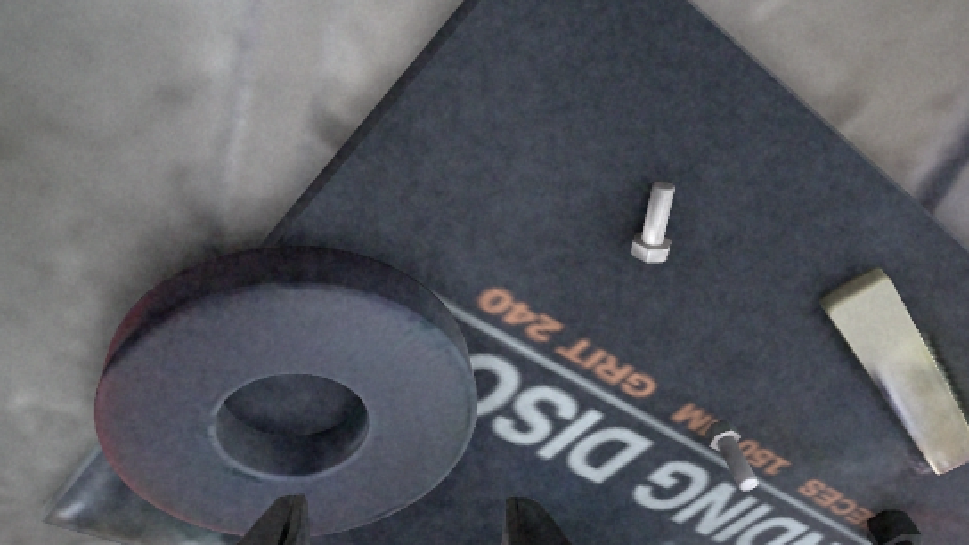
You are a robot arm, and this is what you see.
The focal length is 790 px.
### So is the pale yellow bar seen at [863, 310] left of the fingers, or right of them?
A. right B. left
A

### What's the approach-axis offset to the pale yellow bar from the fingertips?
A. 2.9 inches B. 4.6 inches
B

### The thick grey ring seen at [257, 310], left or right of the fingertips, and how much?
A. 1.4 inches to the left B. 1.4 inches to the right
A

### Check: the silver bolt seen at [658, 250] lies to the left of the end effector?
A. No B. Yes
A

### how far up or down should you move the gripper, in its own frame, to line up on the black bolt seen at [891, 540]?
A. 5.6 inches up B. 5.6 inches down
B

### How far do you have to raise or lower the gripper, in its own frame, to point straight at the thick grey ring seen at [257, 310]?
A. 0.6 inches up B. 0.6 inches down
B

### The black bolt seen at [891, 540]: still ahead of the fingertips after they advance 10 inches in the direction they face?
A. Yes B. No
B

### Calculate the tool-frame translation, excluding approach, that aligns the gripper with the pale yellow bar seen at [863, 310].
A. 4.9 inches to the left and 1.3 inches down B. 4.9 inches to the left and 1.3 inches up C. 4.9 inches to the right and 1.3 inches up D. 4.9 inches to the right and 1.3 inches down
D

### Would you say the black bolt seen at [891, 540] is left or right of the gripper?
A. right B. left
A

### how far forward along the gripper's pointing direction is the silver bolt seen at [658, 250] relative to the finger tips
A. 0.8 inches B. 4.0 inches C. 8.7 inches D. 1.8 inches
B

